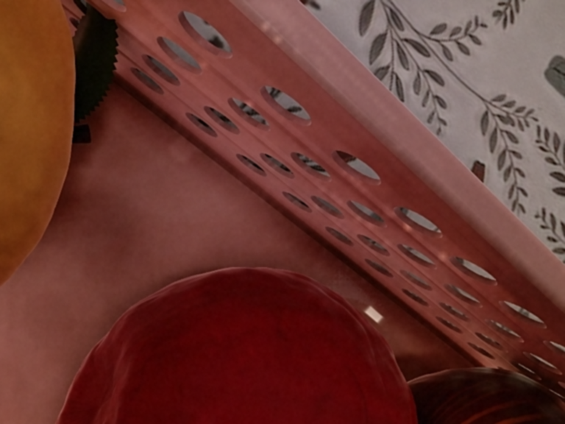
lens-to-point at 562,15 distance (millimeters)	187
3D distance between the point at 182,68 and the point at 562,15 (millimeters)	152
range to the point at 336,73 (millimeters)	66
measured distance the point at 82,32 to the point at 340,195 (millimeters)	57
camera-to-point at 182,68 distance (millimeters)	94
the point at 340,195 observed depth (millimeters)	104
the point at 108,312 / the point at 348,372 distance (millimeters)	71
